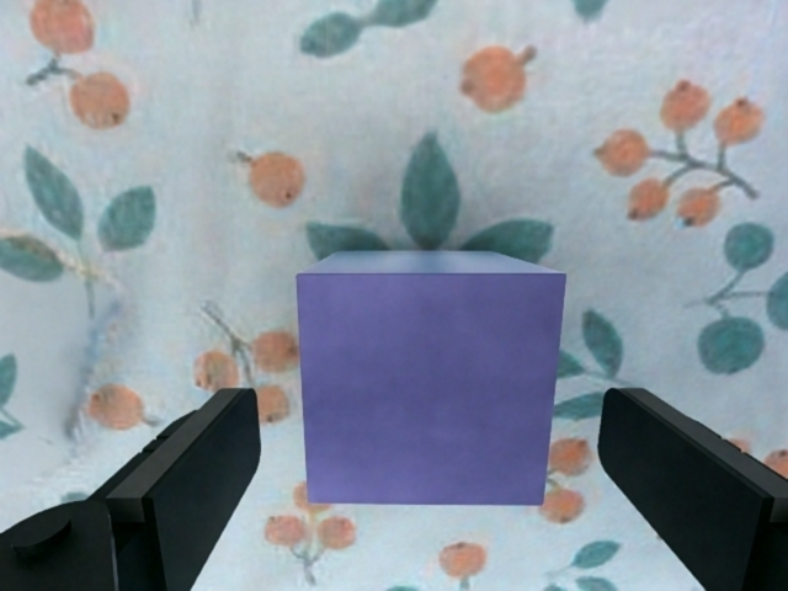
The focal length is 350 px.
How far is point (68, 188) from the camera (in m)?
0.15
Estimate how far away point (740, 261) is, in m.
0.16
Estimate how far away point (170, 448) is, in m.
0.06
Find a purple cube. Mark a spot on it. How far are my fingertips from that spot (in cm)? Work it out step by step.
Where the fingertips would meet: pixel (427, 410), depth: about 9.4 cm
Purple cube: pixel (420, 333), depth: about 9.4 cm
Forward = object depth - fingertip depth = 9.4 - 9.4 = 0.0 cm
Right of the fingertips: about -0.2 cm
Down from the fingertips: about -2.0 cm
Distance = sqrt(forward^2 + right^2 + down^2) = sqrt(0.0^2 + (-0.2)^2 + (-2.0)^2) = 2.0 cm
